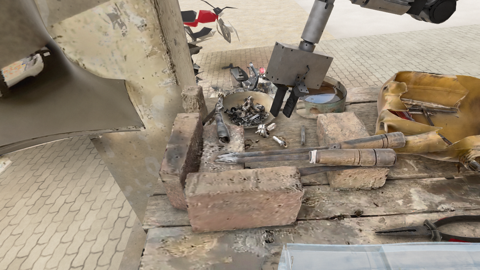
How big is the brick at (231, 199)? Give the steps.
Real span: about 21.0 cm
Opposite edges: (185, 203), (304, 193)
Apparent span = sqrt((304 - 185)^2 + (203 - 193)^2) = 119 px
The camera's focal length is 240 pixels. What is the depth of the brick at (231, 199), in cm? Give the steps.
Distance = focal length * real span / apparent span = 240 * 21.0 / 119 = 42.4 cm
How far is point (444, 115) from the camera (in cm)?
67.7
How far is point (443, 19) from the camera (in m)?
0.566
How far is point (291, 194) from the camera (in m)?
0.414
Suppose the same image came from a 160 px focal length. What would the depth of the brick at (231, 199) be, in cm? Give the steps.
Distance = focal length * real span / apparent span = 160 * 21.0 / 119 = 28.2 cm
